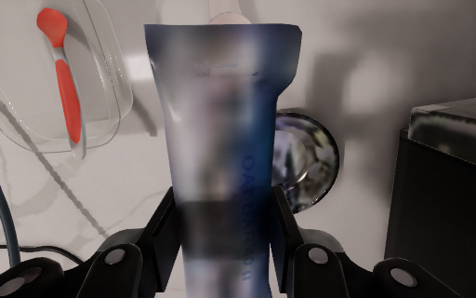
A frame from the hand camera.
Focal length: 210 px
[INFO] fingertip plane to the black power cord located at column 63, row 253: 16.4 centimeters.
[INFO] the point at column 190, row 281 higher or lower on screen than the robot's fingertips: Lower.
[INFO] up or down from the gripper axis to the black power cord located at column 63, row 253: Down.
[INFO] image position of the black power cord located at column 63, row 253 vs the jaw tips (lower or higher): Lower.
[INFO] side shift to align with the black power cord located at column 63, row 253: Left by 26.7 centimeters.
